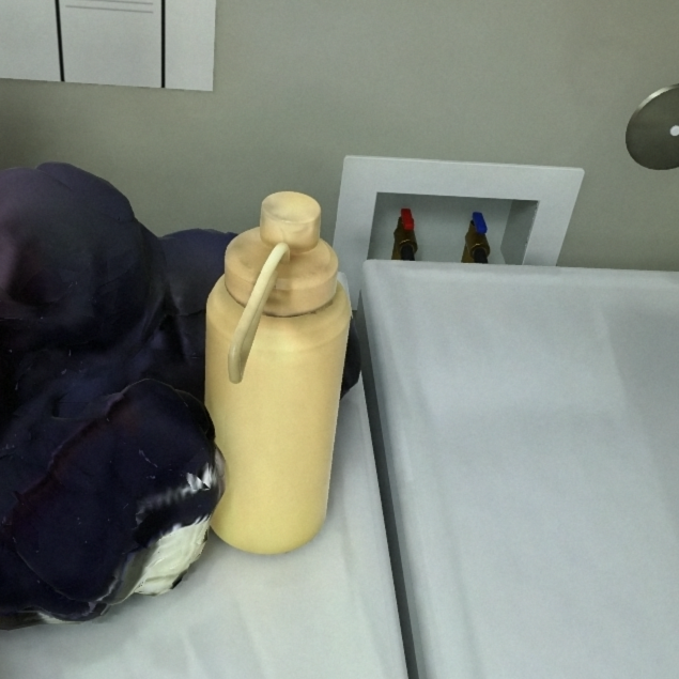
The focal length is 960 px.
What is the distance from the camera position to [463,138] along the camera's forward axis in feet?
3.495

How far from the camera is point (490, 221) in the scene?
1.240 metres

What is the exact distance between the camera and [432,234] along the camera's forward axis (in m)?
1.245

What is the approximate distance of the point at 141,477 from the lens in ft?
1.932

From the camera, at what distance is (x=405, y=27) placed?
3.214 feet

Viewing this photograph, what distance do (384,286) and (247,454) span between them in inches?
14.66

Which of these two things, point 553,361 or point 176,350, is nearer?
point 176,350

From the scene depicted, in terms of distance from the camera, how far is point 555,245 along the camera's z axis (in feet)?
3.809

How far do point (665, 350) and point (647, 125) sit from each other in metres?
0.282

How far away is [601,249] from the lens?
3.860ft

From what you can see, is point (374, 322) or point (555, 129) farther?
point (555, 129)

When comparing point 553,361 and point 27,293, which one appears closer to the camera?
point 27,293

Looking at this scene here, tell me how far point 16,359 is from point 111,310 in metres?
0.067

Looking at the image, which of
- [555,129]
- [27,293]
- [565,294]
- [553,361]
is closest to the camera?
[27,293]

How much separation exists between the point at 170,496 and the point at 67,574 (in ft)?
0.249

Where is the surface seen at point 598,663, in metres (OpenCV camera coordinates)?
(0.175, 0.220, 0.653)

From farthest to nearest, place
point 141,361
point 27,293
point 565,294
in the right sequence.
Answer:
point 565,294 → point 141,361 → point 27,293

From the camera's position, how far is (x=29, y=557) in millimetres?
571

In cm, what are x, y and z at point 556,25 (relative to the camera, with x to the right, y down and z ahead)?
(22.1, -32.1, 99.1)

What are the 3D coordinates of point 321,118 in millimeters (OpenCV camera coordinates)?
(-20, -238, 1036)

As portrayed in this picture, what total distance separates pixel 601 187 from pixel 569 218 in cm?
5.0

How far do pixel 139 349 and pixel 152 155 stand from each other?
1.470ft

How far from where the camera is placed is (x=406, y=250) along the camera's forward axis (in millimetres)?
1152
